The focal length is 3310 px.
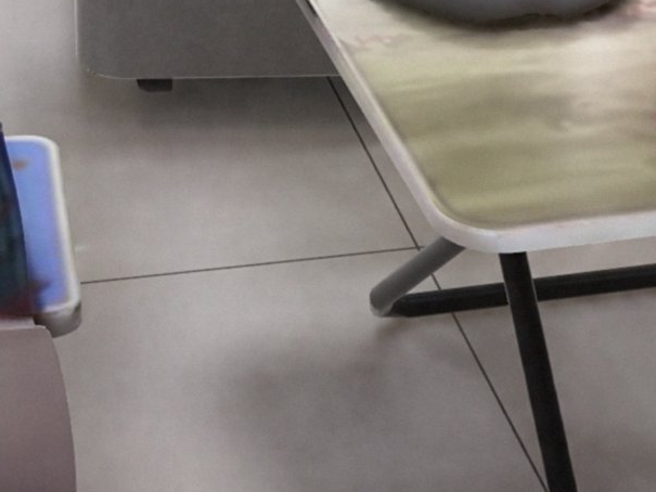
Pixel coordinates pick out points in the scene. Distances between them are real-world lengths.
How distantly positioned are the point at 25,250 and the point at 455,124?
0.977ft

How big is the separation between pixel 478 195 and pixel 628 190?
0.319 ft

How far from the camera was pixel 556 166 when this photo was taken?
2.16 m

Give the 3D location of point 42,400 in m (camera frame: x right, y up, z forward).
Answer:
(-0.181, -0.098, 2.103)

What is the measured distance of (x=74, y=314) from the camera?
2120 millimetres

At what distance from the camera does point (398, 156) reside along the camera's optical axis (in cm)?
217.0

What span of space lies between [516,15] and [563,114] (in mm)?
122

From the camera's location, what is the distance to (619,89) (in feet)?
7.39

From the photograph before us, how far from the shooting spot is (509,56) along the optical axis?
2.29 meters

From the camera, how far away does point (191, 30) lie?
3.14 m

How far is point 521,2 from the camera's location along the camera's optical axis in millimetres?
2305

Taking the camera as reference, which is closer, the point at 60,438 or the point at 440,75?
the point at 60,438

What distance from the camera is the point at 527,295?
2538 mm

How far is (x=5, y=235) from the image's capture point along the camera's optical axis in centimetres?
218.5

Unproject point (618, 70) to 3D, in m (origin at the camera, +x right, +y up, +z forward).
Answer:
(0.200, 0.120, 2.275)

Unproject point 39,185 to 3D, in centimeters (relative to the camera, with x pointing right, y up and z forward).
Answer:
(-19.6, 4.1, 225.1)

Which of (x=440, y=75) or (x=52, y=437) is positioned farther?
(x=440, y=75)

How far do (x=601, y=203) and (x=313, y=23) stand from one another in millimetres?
323

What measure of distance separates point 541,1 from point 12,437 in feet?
1.64

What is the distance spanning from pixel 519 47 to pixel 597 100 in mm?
91
